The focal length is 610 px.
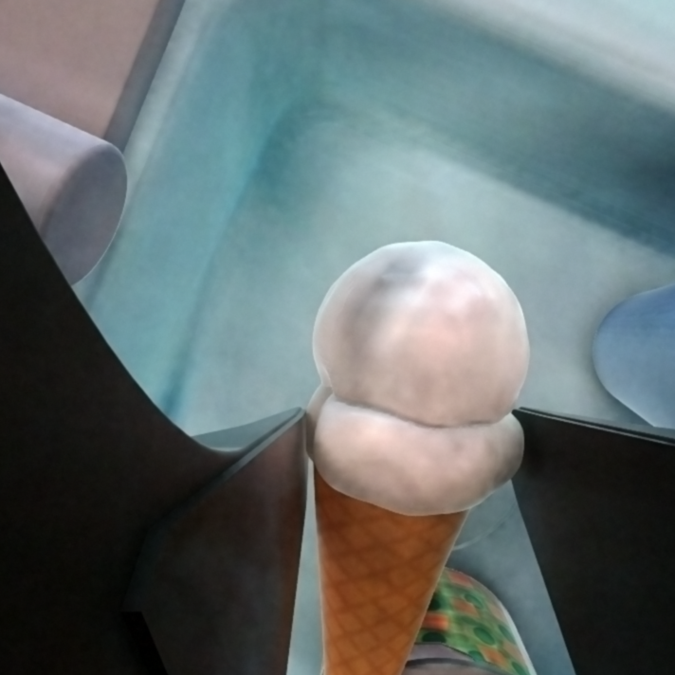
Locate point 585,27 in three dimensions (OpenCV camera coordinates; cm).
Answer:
(5.1, -6.4, 12.7)

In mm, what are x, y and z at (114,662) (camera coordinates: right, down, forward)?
(-10, 15, 28)

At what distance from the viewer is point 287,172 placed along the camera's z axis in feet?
0.609

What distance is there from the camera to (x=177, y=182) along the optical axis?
147 mm

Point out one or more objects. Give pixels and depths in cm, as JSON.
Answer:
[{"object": "ice cream cone", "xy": [404, 410], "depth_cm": 9.3}]

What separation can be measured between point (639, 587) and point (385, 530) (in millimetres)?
39

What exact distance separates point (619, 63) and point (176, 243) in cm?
11.0

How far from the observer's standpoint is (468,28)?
0.435ft

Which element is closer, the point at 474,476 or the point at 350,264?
the point at 474,476

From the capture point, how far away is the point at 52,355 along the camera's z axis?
0.85 inches

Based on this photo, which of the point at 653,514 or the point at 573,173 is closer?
the point at 653,514

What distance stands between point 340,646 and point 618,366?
98mm

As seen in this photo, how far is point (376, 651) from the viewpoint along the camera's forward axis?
0.107 m

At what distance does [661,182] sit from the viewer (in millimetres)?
156

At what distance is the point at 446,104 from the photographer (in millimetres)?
163

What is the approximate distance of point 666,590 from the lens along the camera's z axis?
0.221ft

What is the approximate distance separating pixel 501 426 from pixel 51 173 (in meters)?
0.078

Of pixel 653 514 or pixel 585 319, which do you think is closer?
pixel 653 514
